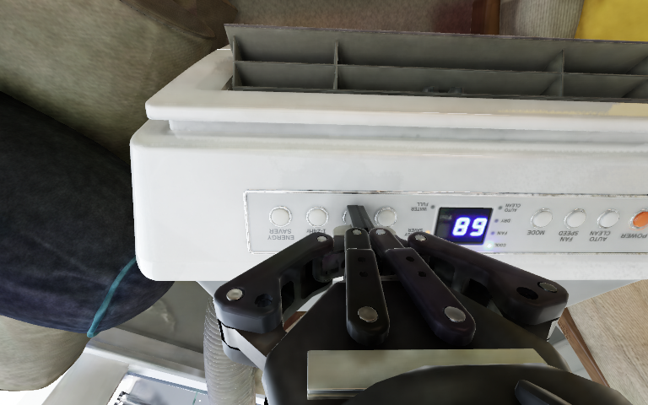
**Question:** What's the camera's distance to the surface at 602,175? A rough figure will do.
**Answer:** About 17 centimeters.

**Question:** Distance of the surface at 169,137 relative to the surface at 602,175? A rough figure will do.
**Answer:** The distance is about 29 centimeters.

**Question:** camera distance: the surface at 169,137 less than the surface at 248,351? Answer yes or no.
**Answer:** no

